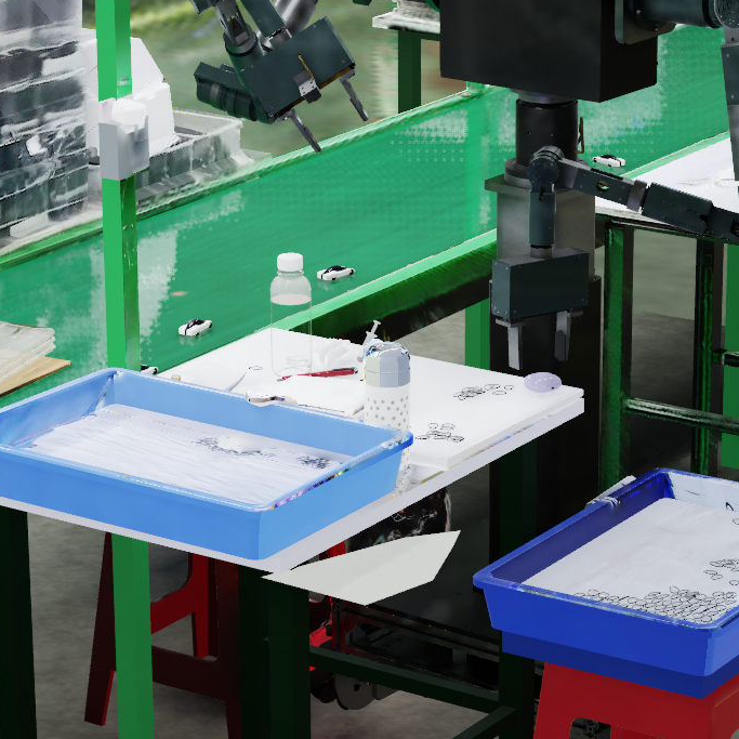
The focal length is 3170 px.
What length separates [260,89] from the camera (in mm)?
4795

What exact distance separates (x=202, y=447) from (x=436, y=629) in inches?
33.33

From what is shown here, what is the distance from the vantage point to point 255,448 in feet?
14.734

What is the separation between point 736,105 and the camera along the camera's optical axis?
473.7 centimetres

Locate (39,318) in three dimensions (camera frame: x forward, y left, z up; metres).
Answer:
(5.284, 0.550, 0.085)

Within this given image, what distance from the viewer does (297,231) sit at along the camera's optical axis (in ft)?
19.005

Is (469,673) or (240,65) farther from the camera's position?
(469,673)

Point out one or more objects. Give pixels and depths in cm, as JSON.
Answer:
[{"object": "white sheet", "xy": [343, 578], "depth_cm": 423.5}, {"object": "clear plastic bottle", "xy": [299, 305], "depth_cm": 482.8}]

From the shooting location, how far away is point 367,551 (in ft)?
14.204

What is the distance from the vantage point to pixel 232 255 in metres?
5.638

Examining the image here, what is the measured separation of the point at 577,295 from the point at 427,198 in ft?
4.153

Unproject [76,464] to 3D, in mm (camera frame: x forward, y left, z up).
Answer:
(4294, 397, -129)

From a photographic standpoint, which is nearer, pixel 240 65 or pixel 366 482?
pixel 366 482

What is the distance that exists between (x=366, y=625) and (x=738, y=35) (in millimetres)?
1290

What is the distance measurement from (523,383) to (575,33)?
1.848 feet

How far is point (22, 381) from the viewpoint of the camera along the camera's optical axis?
16.221 feet

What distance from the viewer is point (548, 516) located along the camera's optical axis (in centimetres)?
520.5

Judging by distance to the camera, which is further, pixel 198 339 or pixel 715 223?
pixel 198 339
